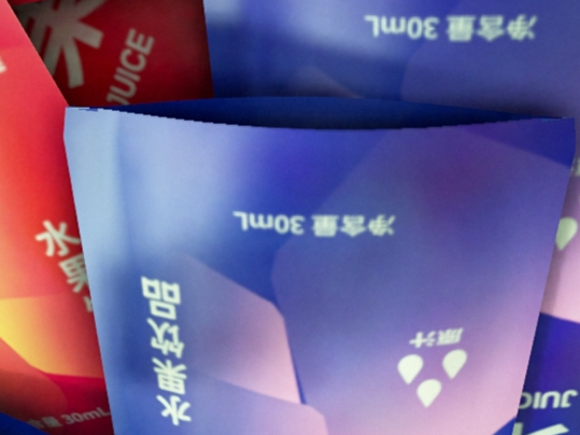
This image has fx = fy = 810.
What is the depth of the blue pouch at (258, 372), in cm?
12.3
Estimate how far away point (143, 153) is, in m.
0.102
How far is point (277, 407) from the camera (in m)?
0.120
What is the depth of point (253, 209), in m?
0.102
